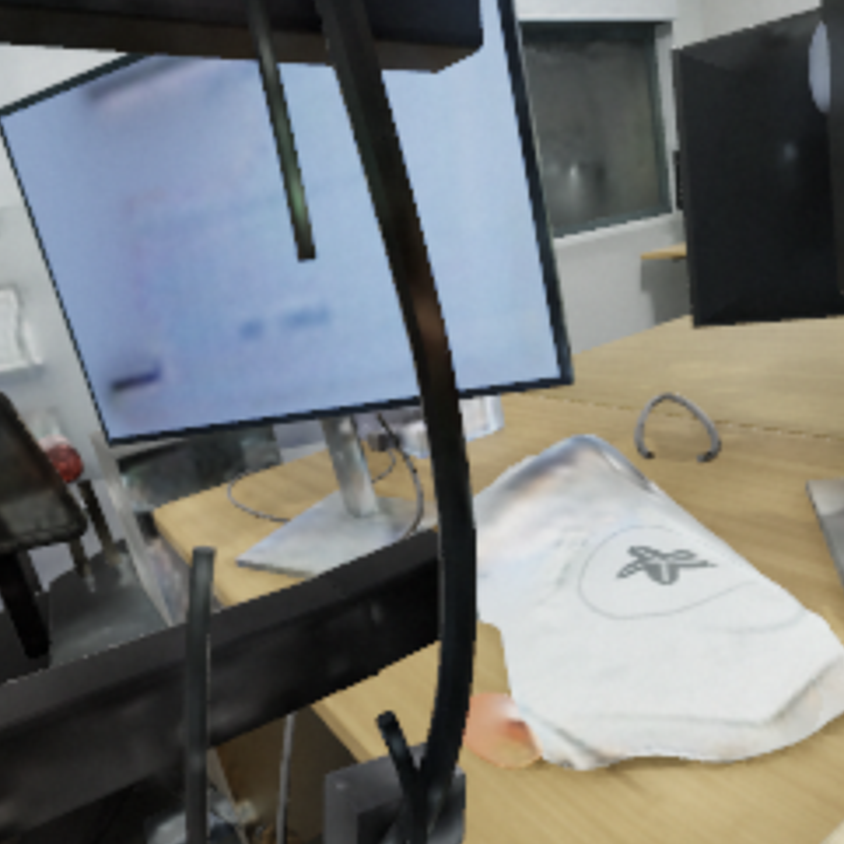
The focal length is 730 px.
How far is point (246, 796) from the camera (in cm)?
127.3
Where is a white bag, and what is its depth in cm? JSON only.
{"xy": [653, 625], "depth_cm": 48.7}
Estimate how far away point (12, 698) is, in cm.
13.7
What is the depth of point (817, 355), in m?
1.23
